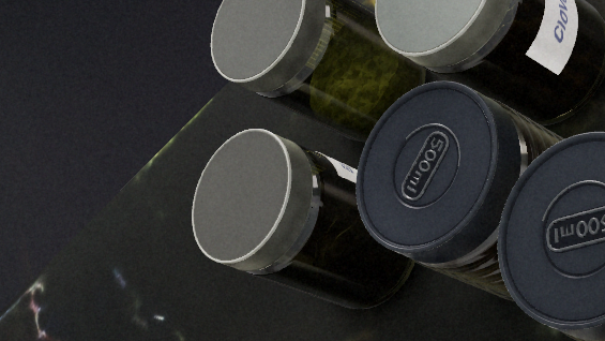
[INFO] Distance (the surface at x=472, y=149, the surface at x=31, y=210): 1.98 m
[INFO] Distance (the surface at x=79, y=100, the surface at x=206, y=89): 0.38 m
[INFO] Distance (the surface at x=42, y=254, the surface at x=47, y=99): 0.34 m
[INFO] distance camera to the surface at x=206, y=89: 2.21 m
[INFO] deeper of the surface at x=527, y=242 and the surface at x=47, y=99: the surface at x=47, y=99
[INFO] the surface at x=79, y=100 observed depth: 2.49 m
[INFO] deeper of the surface at x=42, y=254 and the surface at x=472, y=149: the surface at x=42, y=254
[INFO] depth at the surface at x=31, y=210: 2.49 m
